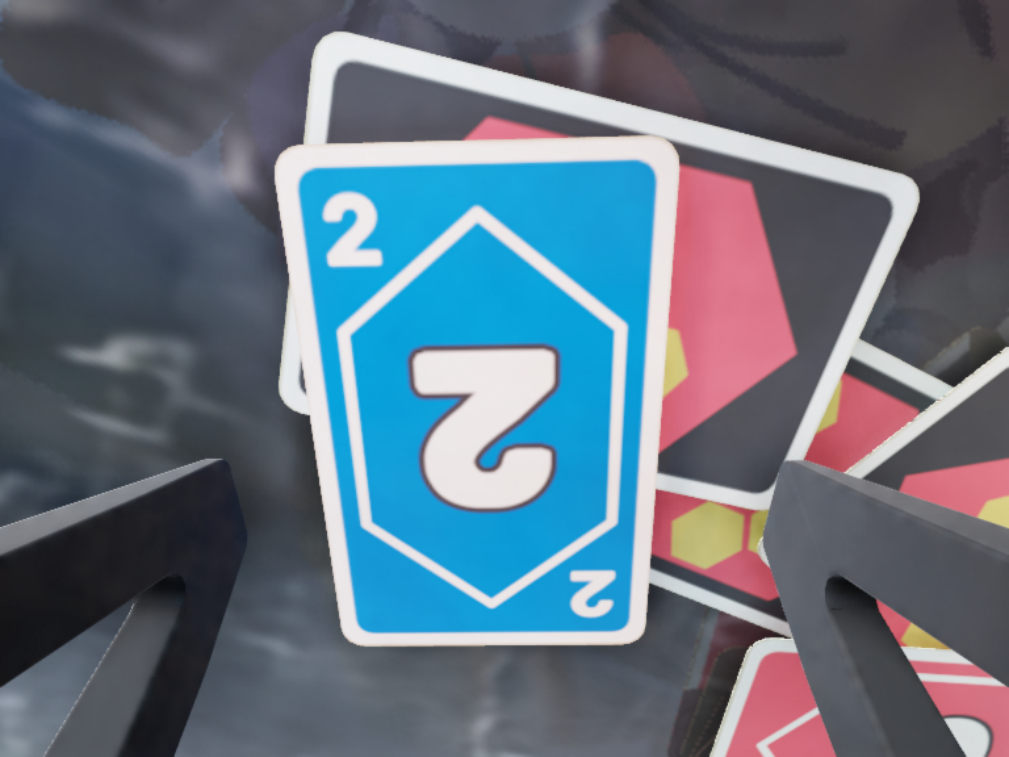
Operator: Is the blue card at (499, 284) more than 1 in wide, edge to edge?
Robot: yes
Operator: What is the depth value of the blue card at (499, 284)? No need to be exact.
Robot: 8 cm
